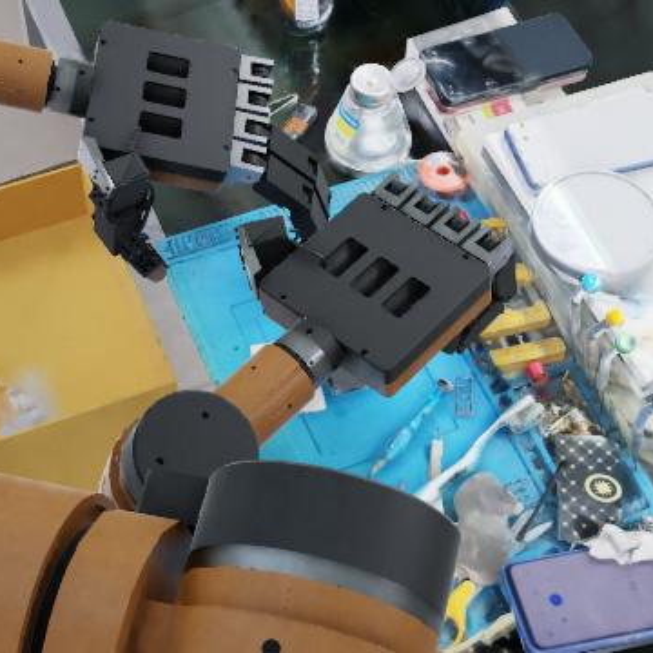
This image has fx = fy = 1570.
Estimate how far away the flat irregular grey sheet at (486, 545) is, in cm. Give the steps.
Real span ≈ 9.7 cm
Edges: (486, 471), (486, 587)
Apparent span = 587 − 471 = 116 px
Distance from the camera = focal length × real span / apparent span = 1570 × 9.7 / 116 = 131.3 cm
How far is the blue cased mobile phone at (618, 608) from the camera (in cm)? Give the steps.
Real span ≈ 7.0 cm
Edges: (609, 558), (625, 643)
Apparent span = √((625 − 609)² + (643 − 558)²) = 86 px
Distance from the camera = focal length × real span / apparent span = 1570 × 7.0 / 86 = 127.8 cm
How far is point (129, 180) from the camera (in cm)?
121.4
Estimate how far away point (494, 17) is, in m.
1.536
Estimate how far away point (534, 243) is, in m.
1.305
